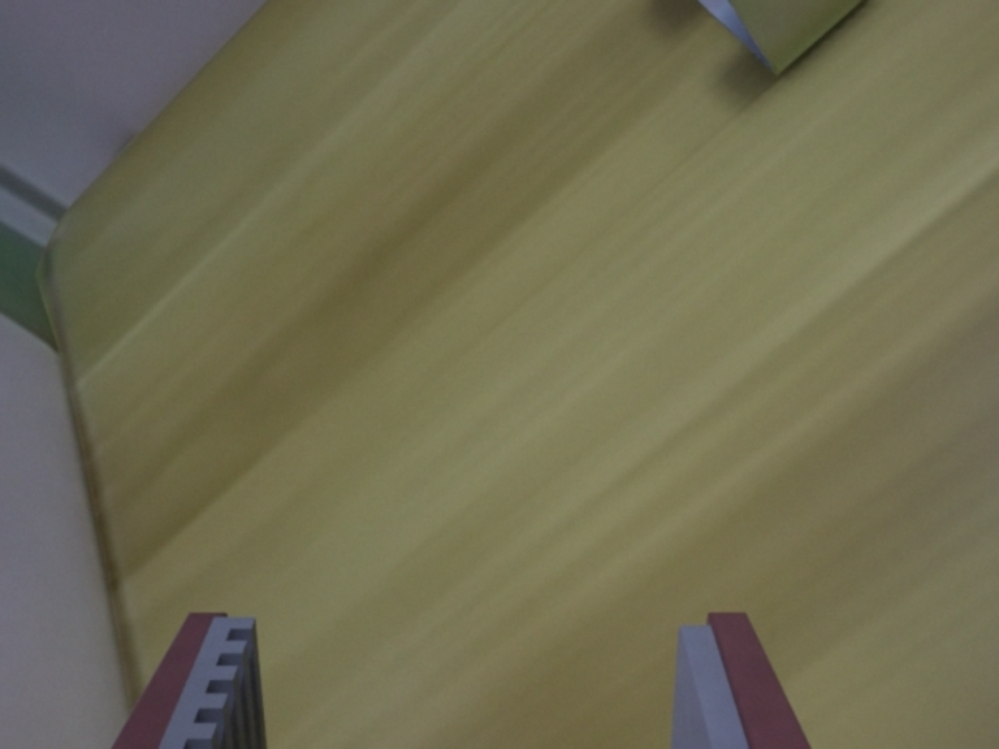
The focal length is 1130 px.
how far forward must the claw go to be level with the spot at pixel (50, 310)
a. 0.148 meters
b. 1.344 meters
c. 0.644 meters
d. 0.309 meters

d

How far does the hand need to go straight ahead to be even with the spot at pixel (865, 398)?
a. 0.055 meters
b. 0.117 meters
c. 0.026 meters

b

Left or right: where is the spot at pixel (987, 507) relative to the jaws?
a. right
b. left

a

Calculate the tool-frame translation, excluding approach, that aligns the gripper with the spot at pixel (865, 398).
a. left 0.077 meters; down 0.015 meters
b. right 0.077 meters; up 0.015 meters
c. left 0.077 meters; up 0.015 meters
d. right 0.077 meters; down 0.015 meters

d

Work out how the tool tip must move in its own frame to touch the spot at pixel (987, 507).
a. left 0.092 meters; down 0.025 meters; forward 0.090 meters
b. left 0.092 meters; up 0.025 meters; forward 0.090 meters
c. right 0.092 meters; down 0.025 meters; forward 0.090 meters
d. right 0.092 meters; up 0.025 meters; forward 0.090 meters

c

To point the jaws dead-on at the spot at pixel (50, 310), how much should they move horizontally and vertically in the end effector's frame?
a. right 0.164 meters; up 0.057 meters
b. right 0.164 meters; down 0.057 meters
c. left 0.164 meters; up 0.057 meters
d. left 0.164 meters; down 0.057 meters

d

